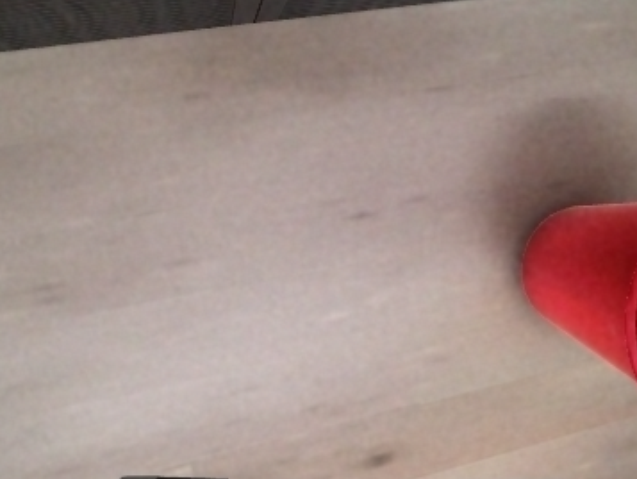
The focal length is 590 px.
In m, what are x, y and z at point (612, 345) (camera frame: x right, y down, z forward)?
(0.095, 0.034, 0.187)

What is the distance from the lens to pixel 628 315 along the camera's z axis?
16.9 cm

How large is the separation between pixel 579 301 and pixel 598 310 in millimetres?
12

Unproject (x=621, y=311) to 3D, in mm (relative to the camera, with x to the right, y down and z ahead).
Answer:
(93, 22, 177)

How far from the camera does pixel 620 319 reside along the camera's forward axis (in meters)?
0.178

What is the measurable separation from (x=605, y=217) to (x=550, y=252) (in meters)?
0.026

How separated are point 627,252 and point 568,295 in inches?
1.31

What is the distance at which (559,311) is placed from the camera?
8.68 inches

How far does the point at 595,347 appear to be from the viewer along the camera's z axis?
0.204m

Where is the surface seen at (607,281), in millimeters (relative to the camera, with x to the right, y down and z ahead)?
(93, 13, 186)

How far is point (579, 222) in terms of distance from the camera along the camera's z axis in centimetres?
22.0

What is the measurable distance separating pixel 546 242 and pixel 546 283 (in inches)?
0.69

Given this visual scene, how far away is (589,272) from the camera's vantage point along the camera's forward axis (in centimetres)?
19.7

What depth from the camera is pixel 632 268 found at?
0.175 meters

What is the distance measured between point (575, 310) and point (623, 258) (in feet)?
0.103

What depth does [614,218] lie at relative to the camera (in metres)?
0.202

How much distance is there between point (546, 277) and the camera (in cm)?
22.6
